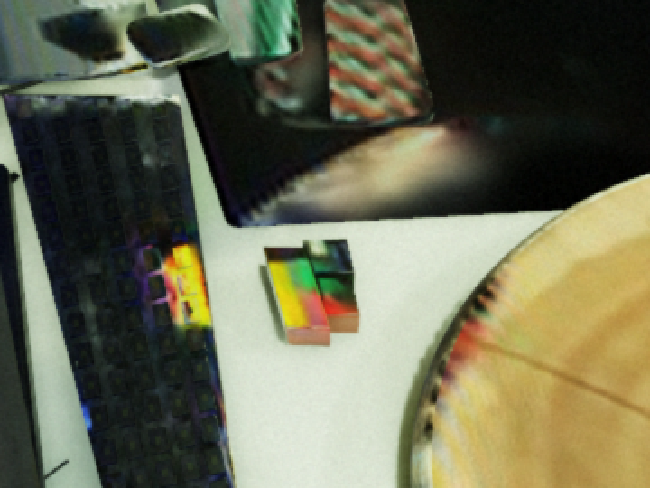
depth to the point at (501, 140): 629 mm.
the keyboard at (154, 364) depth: 554 mm.
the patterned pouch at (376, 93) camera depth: 626 mm.
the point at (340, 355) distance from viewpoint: 573 mm.
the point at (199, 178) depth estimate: 622 mm.
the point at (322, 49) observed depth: 659 mm.
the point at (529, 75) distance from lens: 649 mm.
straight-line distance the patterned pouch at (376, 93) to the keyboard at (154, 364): 232 mm.
